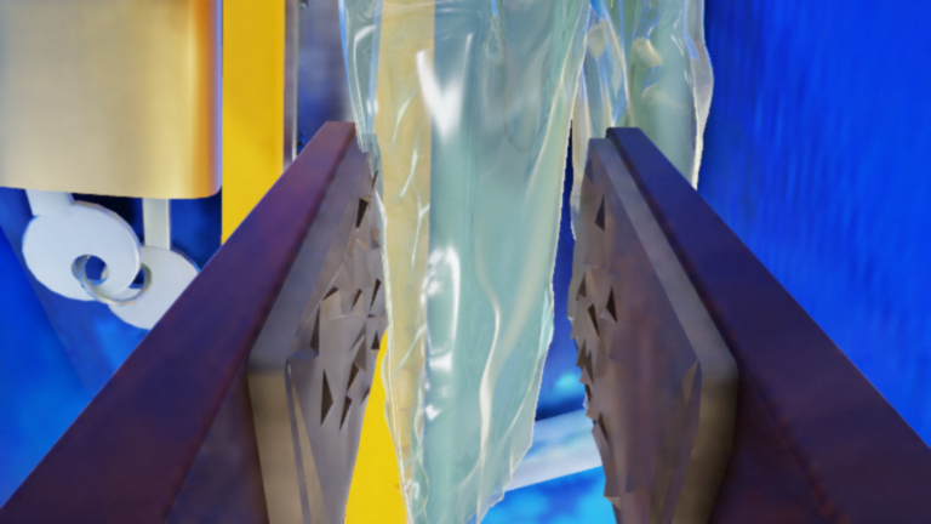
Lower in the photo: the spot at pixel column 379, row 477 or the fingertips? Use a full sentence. The spot at pixel column 379, row 477 is lower in the photo.
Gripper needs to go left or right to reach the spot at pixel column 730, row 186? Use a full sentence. From the hand's current position, the spot at pixel column 730, row 186 is to the right.
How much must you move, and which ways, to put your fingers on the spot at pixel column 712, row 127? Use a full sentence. Getting the fingertips onto the spot at pixel column 712, row 127 requires moving 1.1 inches right, 0.3 inches up and 0.5 inches forward.
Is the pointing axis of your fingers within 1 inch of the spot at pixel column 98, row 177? no
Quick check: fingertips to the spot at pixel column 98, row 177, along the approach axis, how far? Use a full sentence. The forward distance from the fingertips along the approach axis to the spot at pixel column 98, row 177 is 0.6 inches.
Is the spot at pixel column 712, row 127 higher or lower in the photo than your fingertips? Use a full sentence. The spot at pixel column 712, row 127 is higher in the photo.
